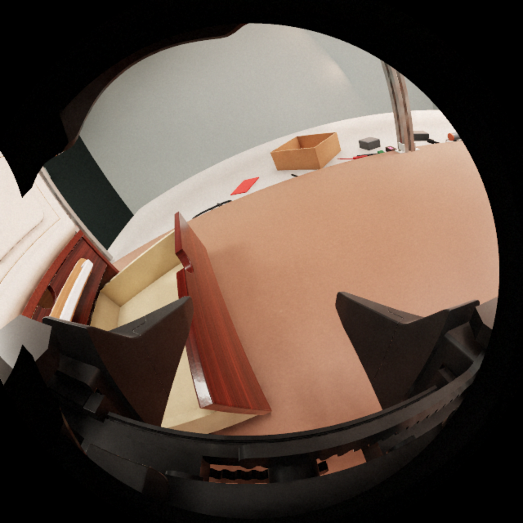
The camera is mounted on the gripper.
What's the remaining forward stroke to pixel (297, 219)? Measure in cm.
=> 26.5 centimeters
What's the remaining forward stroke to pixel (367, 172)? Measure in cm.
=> 32.1 centimeters
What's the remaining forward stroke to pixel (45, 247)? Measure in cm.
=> 7.5 centimeters
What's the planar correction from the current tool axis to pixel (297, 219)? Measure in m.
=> right: 0.080 meters, up: 0.025 meters
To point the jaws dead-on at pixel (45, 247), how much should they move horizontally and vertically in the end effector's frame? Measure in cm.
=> left: 30.8 centimeters, up: 2.9 centimeters
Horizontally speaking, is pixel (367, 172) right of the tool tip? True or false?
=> true
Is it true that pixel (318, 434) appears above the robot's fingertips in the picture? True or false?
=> false
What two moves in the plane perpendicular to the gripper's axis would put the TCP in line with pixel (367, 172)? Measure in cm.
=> right: 26.6 centimeters, up: 14.2 centimeters
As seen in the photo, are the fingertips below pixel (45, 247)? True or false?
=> true
